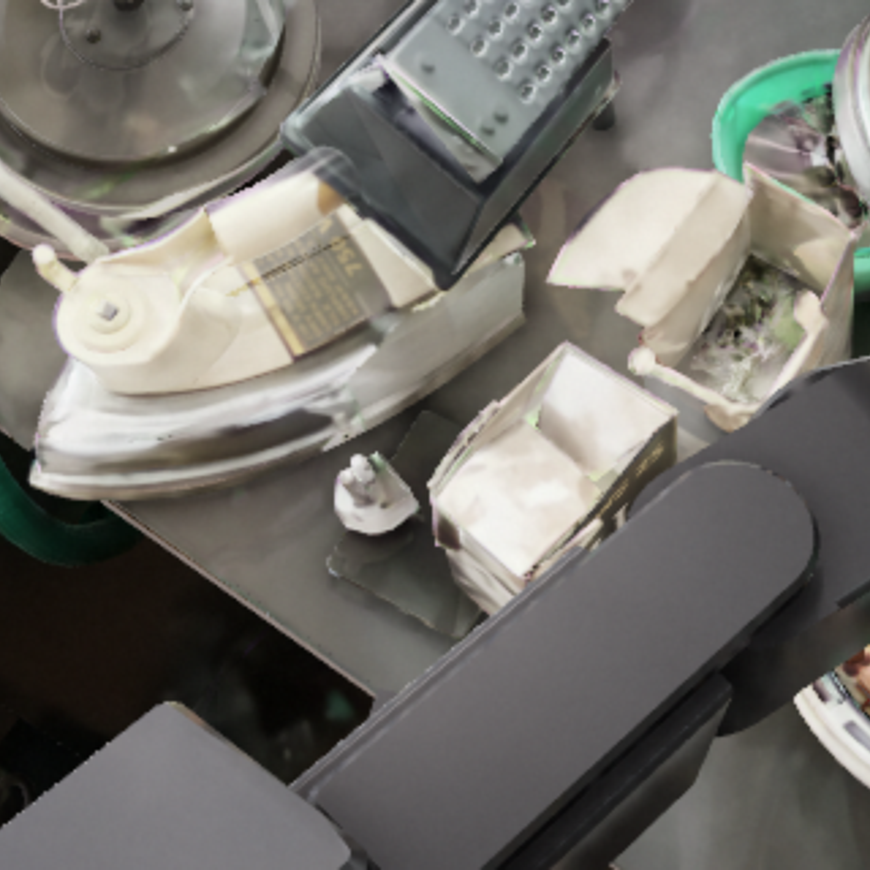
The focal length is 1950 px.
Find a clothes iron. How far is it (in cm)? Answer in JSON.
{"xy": [294, 352], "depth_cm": 83.4}
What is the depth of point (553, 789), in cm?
45.6
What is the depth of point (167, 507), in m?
0.87
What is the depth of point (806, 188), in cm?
85.4
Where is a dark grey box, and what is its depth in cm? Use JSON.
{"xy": [466, 140], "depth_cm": 76.5}
